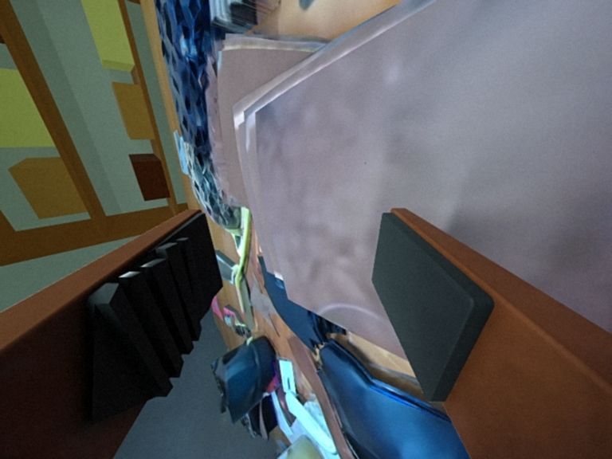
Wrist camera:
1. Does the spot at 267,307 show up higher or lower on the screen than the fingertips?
In the image, the spot at 267,307 appears lower than the fingertips.
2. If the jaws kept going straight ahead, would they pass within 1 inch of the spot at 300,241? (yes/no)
No.
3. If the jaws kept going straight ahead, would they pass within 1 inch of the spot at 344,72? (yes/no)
No.
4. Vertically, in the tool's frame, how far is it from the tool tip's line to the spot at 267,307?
About 12 inches down.
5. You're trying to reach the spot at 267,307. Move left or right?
Left, that's it.
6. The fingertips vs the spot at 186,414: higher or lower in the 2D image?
In the 2D image, the fingertips appear higher than the spot at 186,414.
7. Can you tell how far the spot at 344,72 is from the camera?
Somewhere near 4 inches.
